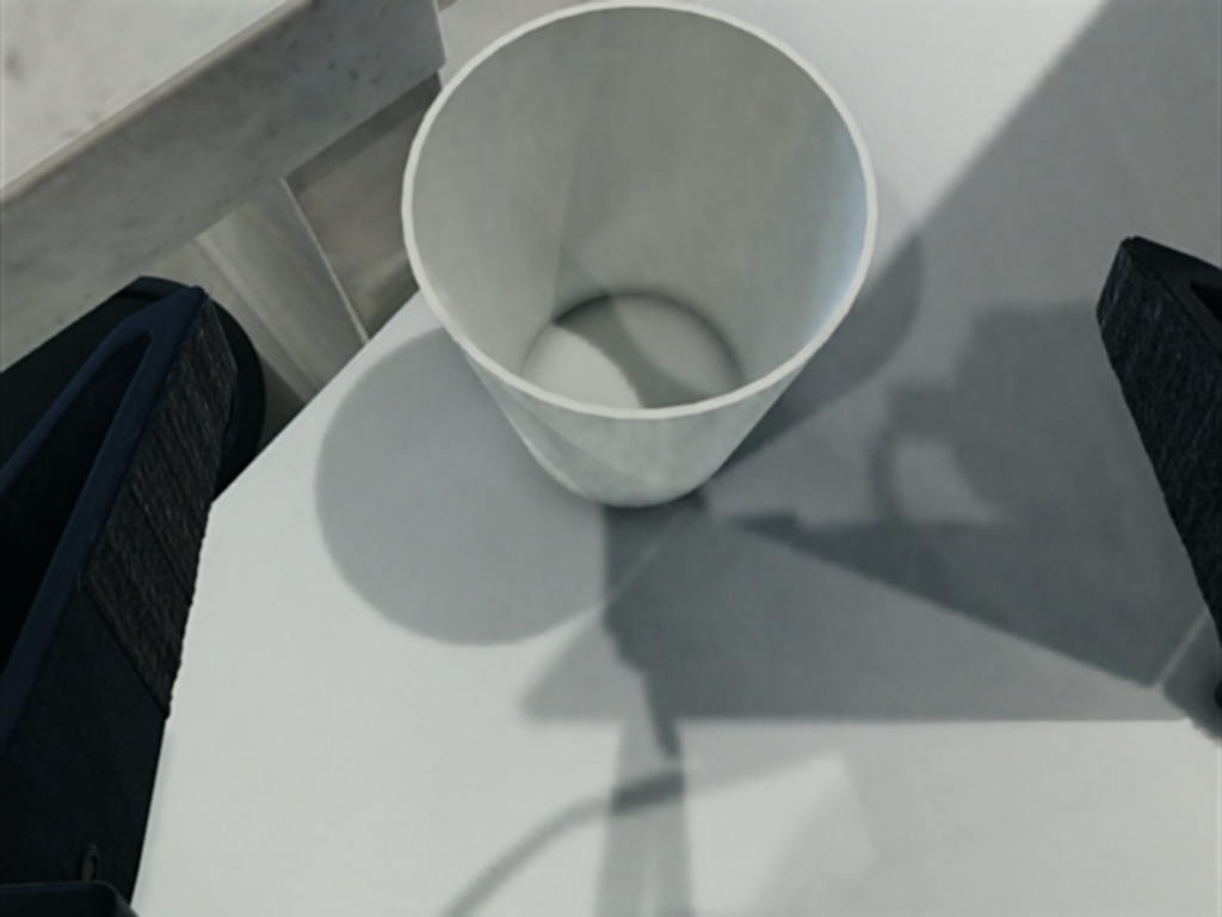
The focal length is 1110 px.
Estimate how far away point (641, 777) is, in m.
0.240
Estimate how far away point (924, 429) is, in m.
0.263
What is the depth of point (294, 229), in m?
0.270
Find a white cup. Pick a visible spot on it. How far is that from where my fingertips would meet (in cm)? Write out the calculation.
Where the fingertips would meet: at (694, 302), depth ≈ 12.2 cm
White cup: at (610, 183), depth ≈ 23.1 cm
Ahead = object depth - fingertip depth = 23.1 - 12.2 = 10.9 cm
Right of the fingertips ≈ -0.9 cm
Down from the fingertips ≈ -4.0 cm
Distance = √(ahead² + right² + down²) = √(10.9² + (-0.9)² + (-4.0)²) = 11.6 cm
